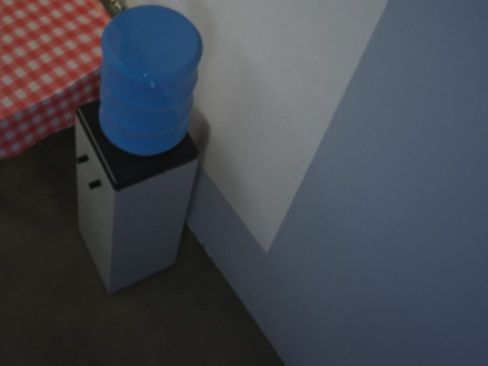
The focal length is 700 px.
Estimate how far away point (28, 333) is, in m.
2.561
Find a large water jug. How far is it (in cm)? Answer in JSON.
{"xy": [151, 105], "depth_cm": 184.1}
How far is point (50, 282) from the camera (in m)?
2.688
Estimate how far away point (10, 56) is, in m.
2.394
